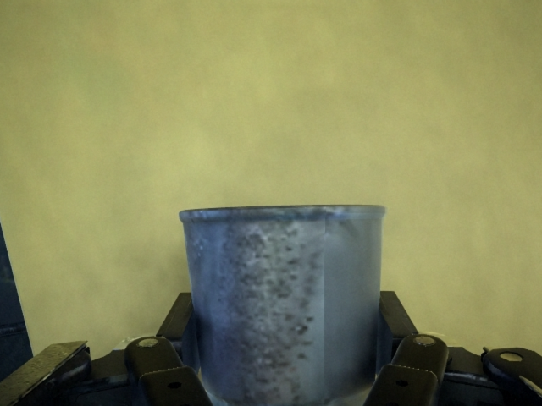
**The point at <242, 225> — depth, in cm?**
It's about 15.2 cm away.

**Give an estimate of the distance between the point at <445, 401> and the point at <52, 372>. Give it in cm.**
Best guess: 9.1 cm.

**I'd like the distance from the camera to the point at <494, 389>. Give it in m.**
Somewhere near 0.134 m.

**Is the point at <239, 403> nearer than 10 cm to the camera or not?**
no

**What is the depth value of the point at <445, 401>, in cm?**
Around 13.8 cm.

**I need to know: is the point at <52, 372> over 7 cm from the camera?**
yes

